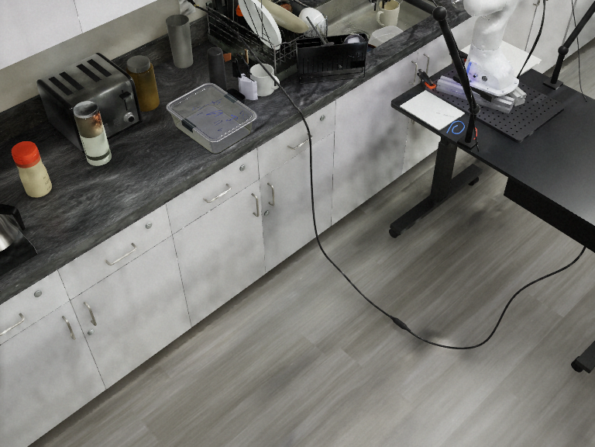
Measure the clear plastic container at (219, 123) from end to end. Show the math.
Physical size ~ 27.1 cm
Edges: (182, 95), (242, 139)
Size in the image = sqrt((242 - 182)**2 + (139 - 95)**2) = 74 px
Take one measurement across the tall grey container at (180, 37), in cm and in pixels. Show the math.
Physical size ~ 19.9 cm
Edges: (176, 14), (184, 68)
Size in the image = sqrt((184 - 176)**2 + (68 - 14)**2) = 55 px
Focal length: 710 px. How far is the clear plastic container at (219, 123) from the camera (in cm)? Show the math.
Distance = focal length * physical size / size in the image = 710 * 27.1 / 74 = 260.0 cm
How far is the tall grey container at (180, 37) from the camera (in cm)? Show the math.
Distance = focal length * physical size / size in the image = 710 * 19.9 / 55 = 256.9 cm
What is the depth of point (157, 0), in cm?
259.9
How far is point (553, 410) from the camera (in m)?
2.681
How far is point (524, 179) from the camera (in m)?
2.457
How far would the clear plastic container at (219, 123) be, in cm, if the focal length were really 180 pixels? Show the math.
Distance = focal length * physical size / size in the image = 180 * 27.1 / 74 = 65.9 cm
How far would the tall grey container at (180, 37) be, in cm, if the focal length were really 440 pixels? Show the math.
Distance = focal length * physical size / size in the image = 440 * 19.9 / 55 = 159.2 cm
